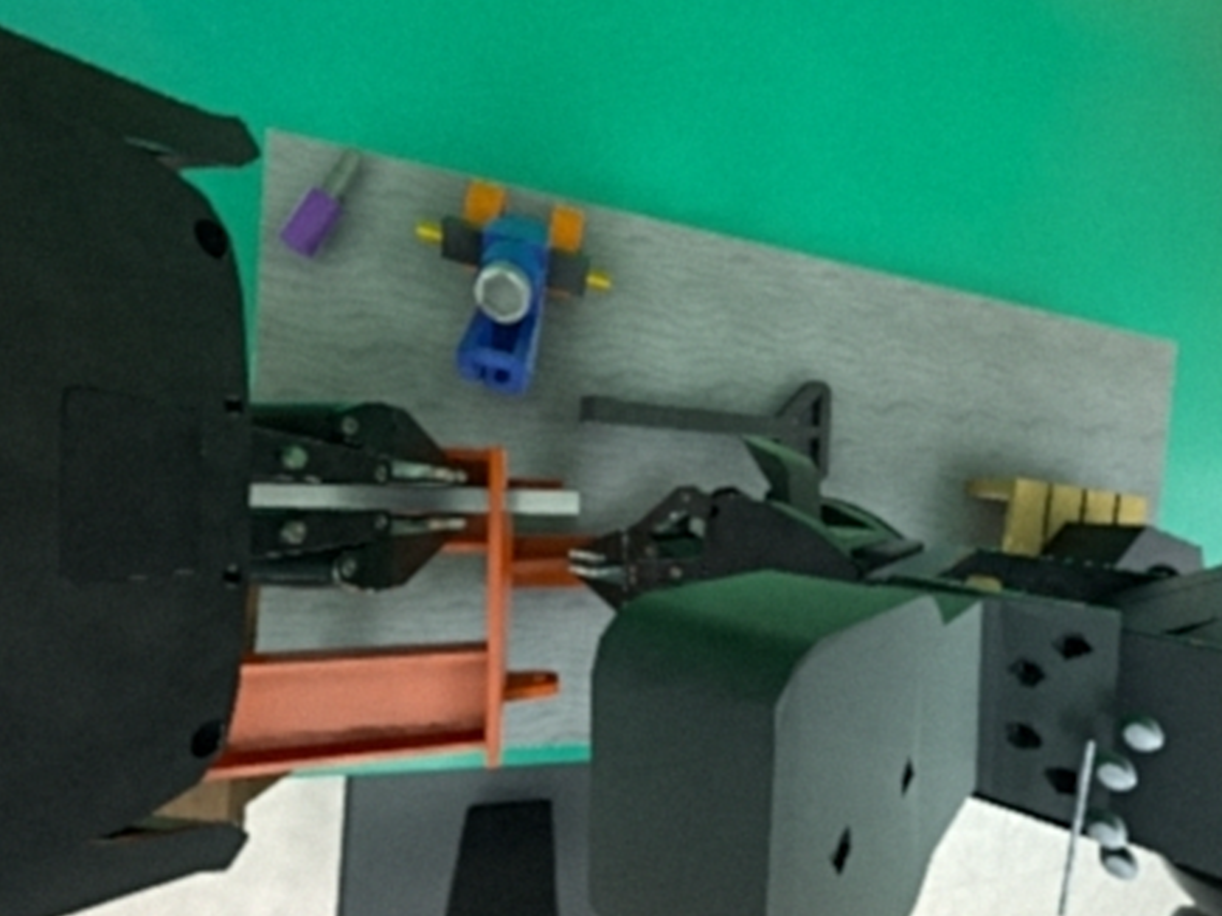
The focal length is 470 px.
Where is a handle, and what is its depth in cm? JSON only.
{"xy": [700, 422], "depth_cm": 26.5}
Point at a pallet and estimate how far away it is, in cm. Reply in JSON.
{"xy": [1035, 495], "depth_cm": 30.7}
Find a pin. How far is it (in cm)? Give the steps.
Location: (304, 240)
Edges: (293, 249), (359, 150)
Apparent size = sqrt((359 - 293)**2 + (249 - 150)**2) = 119 px
Real size ~ 5.9 cm
Distance = focal length * real size / apparent size = 470 * 5.9 / 119 = 23.3 cm
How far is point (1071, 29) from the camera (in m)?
0.45
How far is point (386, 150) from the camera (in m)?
0.31
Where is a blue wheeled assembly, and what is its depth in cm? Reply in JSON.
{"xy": [507, 240], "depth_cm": 19.8}
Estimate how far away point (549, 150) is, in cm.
33.6
